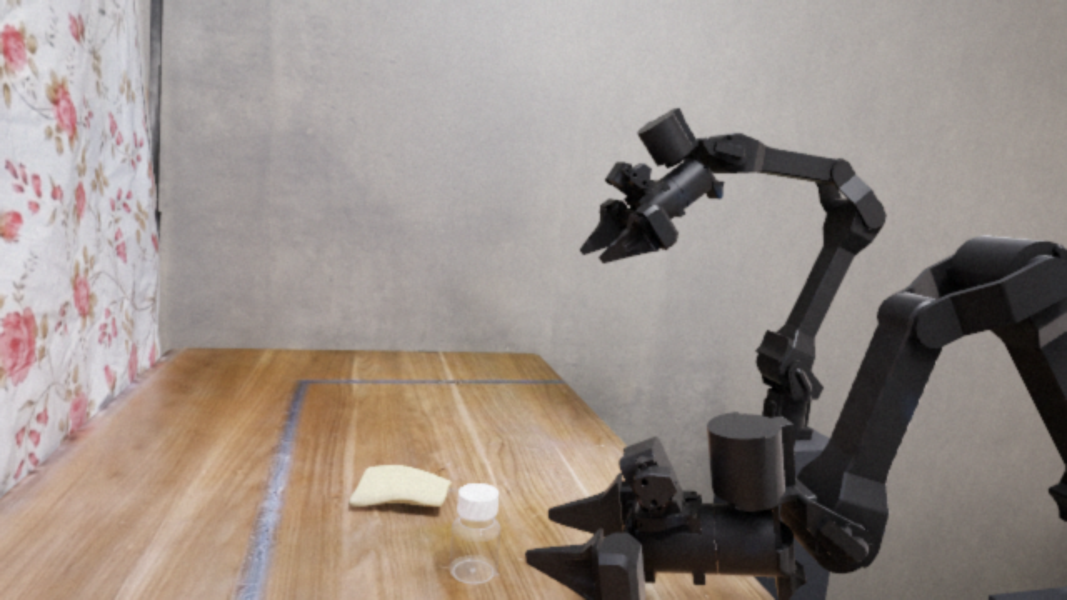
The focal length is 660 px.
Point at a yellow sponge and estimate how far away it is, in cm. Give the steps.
Location: (394, 490)
Opposite edges: (358, 485), (449, 485)
Size in pixels = 449 - 358 = 91 px
Physical size ≈ 10.3 cm
Depth = focal length * physical size / size in pixels = 660 * 10.3 / 91 = 74.7 cm
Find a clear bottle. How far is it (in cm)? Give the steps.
Location: (472, 552)
Opposite edges: (475, 520), (475, 582)
Size in pixels = 582 - 520 = 62 px
Physical size ≈ 5.8 cm
Depth = focal length * physical size / size in pixels = 660 * 5.8 / 62 = 61.7 cm
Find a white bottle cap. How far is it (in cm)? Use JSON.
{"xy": [470, 507], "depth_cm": 59.2}
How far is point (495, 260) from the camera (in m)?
1.439
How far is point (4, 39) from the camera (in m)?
0.728
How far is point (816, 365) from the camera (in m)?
1.656
